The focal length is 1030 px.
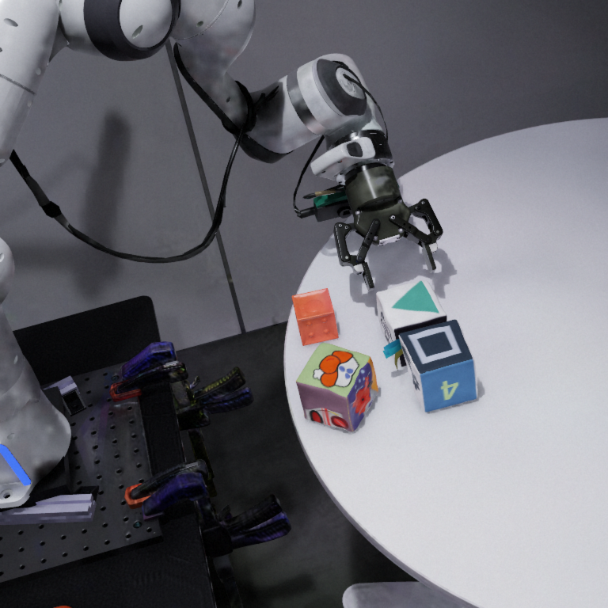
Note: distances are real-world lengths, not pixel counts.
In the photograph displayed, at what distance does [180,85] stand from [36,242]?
478 millimetres

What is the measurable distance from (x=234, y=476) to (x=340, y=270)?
2.687 ft

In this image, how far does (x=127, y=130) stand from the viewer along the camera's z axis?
2.125 meters

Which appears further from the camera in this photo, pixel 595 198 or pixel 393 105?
pixel 393 105

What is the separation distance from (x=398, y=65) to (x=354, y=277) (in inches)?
30.56

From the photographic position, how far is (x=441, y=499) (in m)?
1.259

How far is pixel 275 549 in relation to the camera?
210.9cm

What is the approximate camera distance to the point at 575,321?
1.441m

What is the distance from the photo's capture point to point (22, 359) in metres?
1.203

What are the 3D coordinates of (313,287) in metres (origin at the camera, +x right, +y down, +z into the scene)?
(0.014, -0.025, 1.572)

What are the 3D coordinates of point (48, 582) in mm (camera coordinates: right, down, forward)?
(-296, 323, 1199)

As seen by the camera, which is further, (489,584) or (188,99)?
(188,99)

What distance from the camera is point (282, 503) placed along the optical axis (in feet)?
7.184

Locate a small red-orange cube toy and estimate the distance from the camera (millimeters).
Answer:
[319, 319], 1458 millimeters

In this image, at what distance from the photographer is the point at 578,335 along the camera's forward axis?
1.422 meters

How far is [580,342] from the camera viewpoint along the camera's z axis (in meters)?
1.412

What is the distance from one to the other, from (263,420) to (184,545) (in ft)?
3.794

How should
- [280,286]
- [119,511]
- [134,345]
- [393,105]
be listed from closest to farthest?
[119,511] < [134,345] < [393,105] < [280,286]
